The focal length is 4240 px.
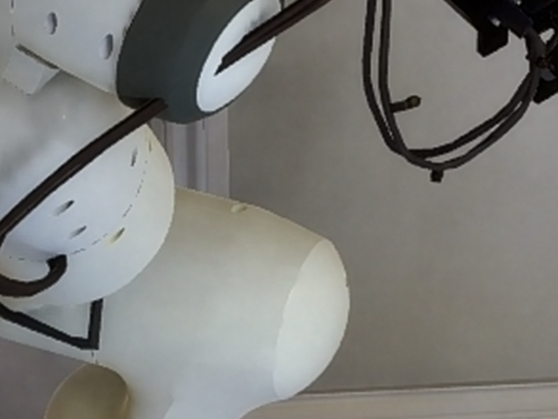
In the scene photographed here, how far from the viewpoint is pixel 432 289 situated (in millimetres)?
3662

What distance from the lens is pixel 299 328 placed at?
2.36 meters

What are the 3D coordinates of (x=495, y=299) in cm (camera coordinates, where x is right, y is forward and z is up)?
(18.8, 367.6, -7.8)

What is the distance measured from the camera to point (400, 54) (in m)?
3.47

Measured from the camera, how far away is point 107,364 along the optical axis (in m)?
2.40

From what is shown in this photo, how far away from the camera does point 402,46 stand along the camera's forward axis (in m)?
3.47

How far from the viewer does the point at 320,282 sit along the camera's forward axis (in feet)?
7.76

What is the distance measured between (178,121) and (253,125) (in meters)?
1.40

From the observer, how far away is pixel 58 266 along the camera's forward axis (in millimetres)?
2209

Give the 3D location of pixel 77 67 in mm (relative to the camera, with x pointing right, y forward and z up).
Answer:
(-100, 2112, 70)

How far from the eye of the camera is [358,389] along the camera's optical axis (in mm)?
3737

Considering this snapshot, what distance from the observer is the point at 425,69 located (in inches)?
137.22

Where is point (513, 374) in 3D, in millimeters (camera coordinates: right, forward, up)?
(207, 3742, -145)
